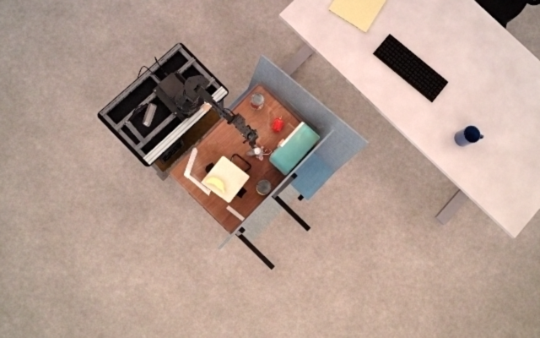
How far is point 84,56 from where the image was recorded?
113.22 inches

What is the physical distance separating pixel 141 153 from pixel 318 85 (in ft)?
4.17

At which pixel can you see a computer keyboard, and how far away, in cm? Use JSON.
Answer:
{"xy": [428, 76], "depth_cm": 224.4}

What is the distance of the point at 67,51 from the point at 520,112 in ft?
8.24

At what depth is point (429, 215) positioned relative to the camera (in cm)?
290.7

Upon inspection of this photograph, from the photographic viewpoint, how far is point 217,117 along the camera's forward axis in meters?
2.72

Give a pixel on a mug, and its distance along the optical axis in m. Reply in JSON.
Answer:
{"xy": [467, 136], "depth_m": 2.230}

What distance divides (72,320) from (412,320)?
6.332 ft

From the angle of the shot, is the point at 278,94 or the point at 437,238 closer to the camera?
the point at 278,94

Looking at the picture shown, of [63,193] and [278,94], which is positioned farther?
[63,193]

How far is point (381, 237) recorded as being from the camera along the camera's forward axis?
2863mm

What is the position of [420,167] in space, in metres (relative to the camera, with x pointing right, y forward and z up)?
(0.927, 2.947, 0.008)

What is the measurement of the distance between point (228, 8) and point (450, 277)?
2131 mm

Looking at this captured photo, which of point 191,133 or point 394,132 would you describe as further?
point 394,132

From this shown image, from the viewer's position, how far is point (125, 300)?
2688 mm

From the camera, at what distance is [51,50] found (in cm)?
286.4

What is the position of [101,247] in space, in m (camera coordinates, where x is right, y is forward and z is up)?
(-0.957, 2.720, -0.444)

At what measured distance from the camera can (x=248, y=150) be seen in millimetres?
2201

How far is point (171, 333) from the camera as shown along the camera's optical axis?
2.68 meters
